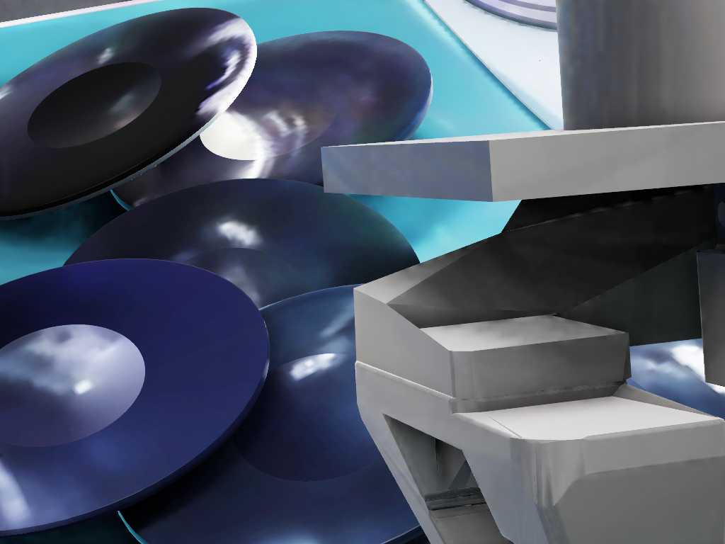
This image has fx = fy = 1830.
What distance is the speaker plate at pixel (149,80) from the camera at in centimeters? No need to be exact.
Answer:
I'd estimate 42 centimeters.
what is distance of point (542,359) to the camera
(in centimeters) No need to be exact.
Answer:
Estimated at 19 centimeters.
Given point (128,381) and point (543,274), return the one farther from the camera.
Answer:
Point (128,381).
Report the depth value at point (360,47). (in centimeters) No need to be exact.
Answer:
About 45 centimeters from the camera.
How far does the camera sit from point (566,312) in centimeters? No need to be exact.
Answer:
It's about 22 centimeters away.
